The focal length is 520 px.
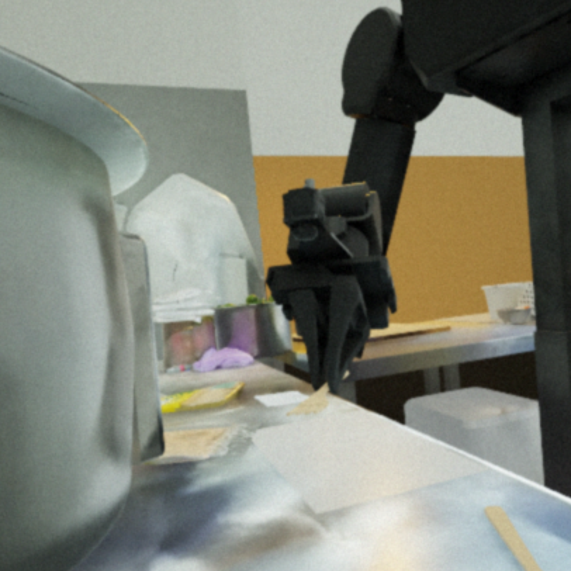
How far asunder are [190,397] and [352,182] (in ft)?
1.235

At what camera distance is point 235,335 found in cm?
118.0

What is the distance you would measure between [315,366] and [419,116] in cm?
48.1

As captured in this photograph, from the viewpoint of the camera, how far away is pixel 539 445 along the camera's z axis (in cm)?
112.4

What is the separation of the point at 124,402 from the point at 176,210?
104.6cm

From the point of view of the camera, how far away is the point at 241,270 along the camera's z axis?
4.478ft

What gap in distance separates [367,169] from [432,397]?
84.8 cm

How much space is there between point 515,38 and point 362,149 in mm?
232

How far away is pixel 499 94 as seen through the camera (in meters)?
0.635

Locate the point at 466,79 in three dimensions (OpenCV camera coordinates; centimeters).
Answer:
(21.5, -24.2, 60.7)

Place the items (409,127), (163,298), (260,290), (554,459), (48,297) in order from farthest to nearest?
(260,290) > (163,298) > (409,127) > (554,459) > (48,297)

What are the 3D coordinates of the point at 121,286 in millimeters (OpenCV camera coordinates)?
(-98, 1, 323)

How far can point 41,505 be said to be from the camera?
23.1cm

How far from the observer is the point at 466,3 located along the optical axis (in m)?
0.552

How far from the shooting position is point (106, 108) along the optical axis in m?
0.266

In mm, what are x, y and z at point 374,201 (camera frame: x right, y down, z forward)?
(82, -75, 466)

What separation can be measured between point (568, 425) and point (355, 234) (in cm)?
39.4

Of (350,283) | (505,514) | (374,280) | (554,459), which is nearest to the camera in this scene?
(505,514)

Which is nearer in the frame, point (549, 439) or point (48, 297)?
point (48, 297)

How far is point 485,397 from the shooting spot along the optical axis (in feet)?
4.230

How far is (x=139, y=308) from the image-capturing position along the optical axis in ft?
1.262

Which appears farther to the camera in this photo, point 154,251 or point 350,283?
point 154,251

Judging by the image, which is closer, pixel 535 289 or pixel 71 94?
pixel 71 94
